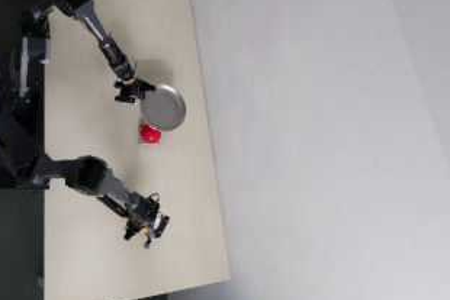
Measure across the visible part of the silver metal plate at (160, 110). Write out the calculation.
Physical size: about 20.0 cm
Opposite edges: (162, 84), (162, 131)
Size in pixels = 131 - 84 = 47 px
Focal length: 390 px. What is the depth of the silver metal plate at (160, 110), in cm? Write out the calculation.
Depth = focal length * physical size / size in pixels = 390 * 20.0 / 47 = 166.0 cm
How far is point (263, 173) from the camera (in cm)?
139.3
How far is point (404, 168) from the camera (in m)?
0.905
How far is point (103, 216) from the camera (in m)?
1.451
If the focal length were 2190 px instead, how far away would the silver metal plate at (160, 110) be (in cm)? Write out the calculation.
Depth = focal length * physical size / size in pixels = 2190 * 20.0 / 47 = 931.9 cm
